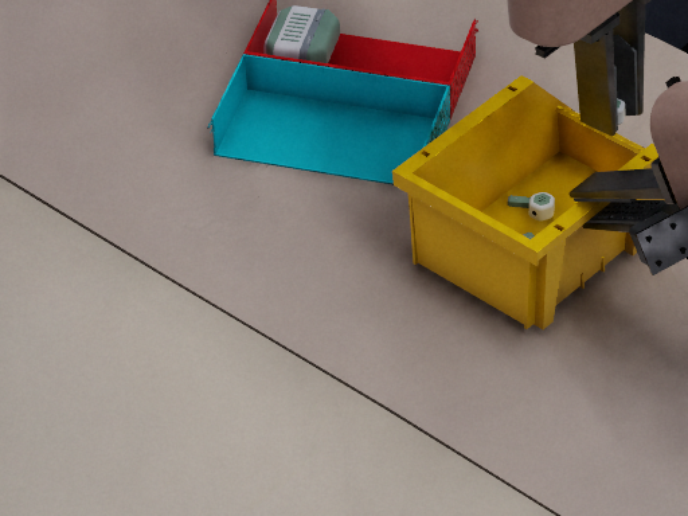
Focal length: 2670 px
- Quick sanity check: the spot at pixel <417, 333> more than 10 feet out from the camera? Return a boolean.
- False
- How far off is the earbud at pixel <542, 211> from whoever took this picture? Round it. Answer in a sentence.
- The image puts the earbud at pixel <542, 211> at a depth of 6 feet.
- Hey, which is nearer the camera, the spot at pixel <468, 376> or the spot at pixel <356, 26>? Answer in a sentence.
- For the spot at pixel <468, 376> versus the spot at pixel <356, 26>, closer to the camera is the spot at pixel <468, 376>.
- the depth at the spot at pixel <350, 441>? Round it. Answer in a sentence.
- In this image, the depth of the spot at pixel <350, 441> is roughly 5 feet.
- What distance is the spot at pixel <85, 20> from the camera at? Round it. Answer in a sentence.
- By my estimate, the spot at pixel <85, 20> is 6 feet from the camera.
